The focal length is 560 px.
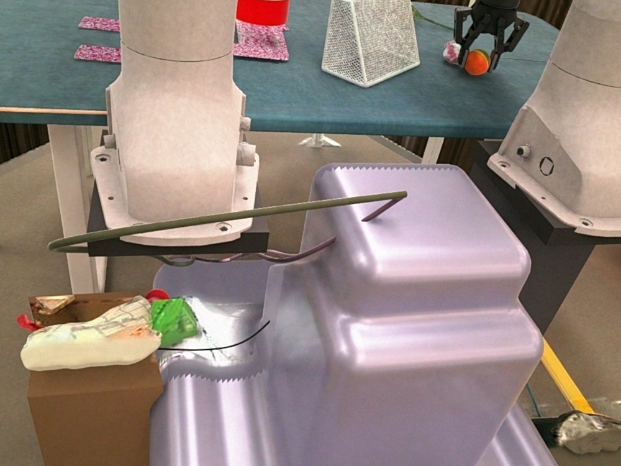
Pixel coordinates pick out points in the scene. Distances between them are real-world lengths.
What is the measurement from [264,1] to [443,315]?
64.5 cm

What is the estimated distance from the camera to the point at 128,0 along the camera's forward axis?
0.498m

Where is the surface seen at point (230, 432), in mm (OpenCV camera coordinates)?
(-114, 283, 798)

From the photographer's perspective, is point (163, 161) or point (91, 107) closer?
point (163, 161)

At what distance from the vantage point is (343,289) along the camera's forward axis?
22.54 inches

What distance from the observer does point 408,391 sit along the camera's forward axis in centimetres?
58.1

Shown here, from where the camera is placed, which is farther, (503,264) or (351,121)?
(351,121)

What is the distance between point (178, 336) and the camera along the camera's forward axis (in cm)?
88.1

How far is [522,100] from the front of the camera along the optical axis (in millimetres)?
1010

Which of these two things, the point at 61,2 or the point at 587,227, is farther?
the point at 61,2

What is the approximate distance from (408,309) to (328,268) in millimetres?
100

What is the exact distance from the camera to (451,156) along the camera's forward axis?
1.845 m

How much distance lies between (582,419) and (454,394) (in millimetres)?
805

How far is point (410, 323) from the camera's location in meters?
0.580

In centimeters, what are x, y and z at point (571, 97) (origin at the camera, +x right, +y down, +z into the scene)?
(30.9, -16.0, 66.3)

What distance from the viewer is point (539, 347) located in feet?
1.967

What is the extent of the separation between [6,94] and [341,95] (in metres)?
0.487

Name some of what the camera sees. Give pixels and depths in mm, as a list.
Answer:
- green block (167, 311): 871 mm
- brown container (87, 379): 808 mm
- pink spread cards (278, 34): 1093 mm
